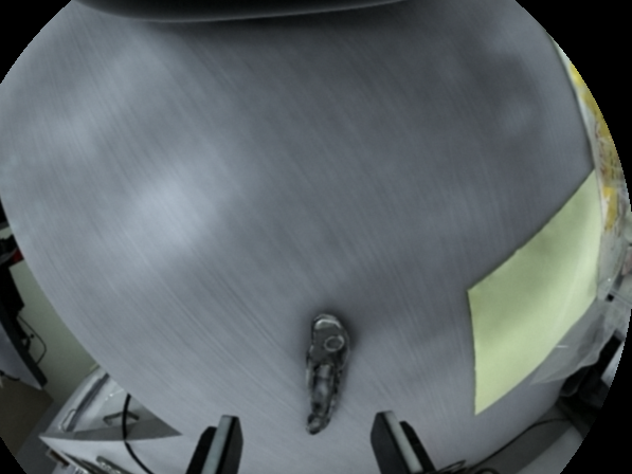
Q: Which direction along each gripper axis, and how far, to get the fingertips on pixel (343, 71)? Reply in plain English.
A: The hand-frame displacement from the fingertips to pixel (343, 71) is 1.7 cm right, 16.0 cm up and 1.8 cm forward.
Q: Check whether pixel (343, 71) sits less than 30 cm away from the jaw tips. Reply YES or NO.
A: YES
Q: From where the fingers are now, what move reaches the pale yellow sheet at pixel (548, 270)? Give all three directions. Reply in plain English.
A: That's 21.0 cm right, 6.0 cm up and 3.5 cm forward.
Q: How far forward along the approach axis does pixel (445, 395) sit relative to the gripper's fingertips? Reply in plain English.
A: Estimated 6.3 cm.
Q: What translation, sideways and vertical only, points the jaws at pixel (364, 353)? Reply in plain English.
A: Shift it 3.9 cm right and 0.6 cm up.
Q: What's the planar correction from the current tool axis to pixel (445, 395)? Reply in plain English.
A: In gripper coordinates, pointing the fingers straight at pixel (445, 395) calls for a shift of 13.3 cm right and 6.1 cm down.
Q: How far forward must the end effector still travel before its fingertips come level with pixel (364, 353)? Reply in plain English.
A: Roughly 4.9 cm.
